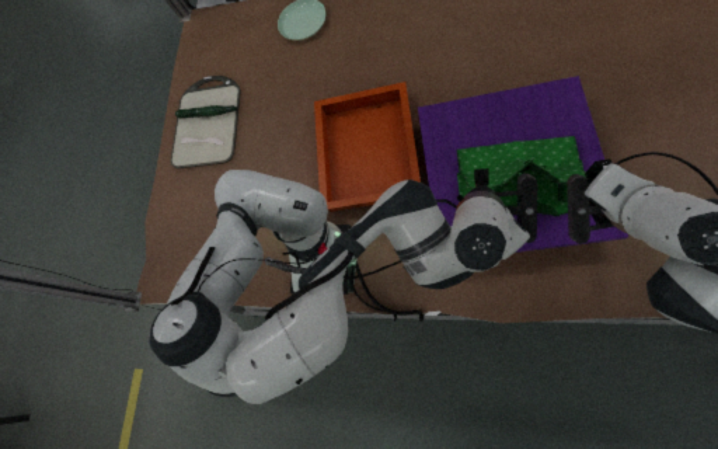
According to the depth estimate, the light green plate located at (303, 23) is 1.49 metres from the camera.
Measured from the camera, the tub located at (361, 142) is 1.28 metres away.
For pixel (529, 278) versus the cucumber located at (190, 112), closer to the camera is pixel (529, 278).
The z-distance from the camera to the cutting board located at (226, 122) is 1.41 metres.
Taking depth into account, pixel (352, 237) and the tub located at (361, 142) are 0.72 metres apart.
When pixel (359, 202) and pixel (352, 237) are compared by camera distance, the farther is pixel (359, 202).
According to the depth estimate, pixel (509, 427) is 1.57 metres from the camera.
